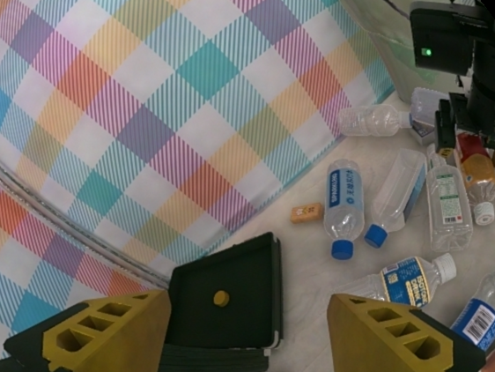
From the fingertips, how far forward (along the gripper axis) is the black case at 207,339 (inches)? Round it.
7 inches
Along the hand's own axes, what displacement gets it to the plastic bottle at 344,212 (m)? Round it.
right 0.13 meters / down 0.04 meters / forward 0.20 meters
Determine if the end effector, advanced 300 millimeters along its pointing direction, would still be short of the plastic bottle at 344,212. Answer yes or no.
no
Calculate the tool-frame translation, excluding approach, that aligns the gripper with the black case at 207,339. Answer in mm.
left 65 millimeters / down 307 millimeters
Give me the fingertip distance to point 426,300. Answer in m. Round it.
0.22 meters
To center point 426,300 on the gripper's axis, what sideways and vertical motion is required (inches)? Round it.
right 8 inches / down 3 inches
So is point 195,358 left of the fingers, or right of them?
left
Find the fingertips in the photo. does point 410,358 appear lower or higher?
lower
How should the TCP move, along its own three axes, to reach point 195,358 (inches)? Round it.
left 2 inches / down 5 inches / forward 1 inch
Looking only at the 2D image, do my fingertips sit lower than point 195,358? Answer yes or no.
no
